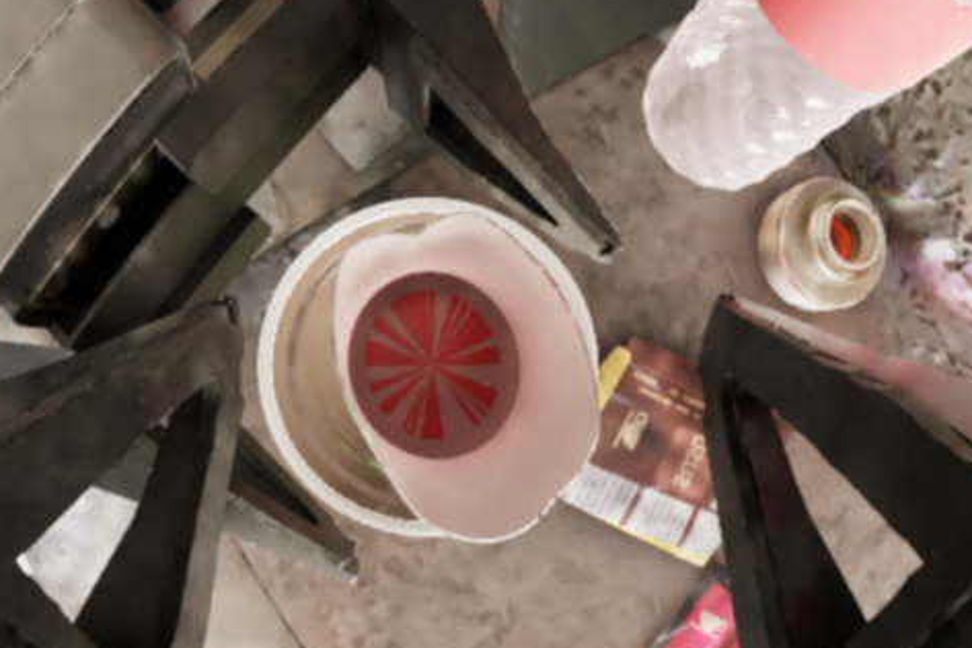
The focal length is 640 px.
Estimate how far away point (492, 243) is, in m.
0.113
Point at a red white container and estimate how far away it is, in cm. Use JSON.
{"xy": [506, 385], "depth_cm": 17.3}
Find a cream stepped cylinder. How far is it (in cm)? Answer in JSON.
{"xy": [806, 206], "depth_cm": 23.0}
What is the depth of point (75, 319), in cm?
13.3
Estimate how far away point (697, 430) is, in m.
0.228
